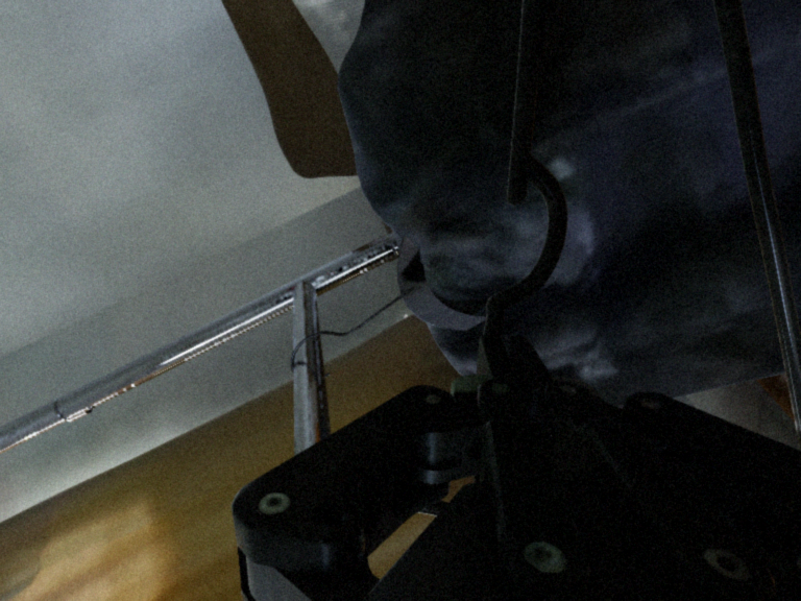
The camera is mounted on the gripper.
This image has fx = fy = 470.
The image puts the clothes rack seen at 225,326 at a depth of 18 inches.
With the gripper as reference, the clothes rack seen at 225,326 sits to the left.
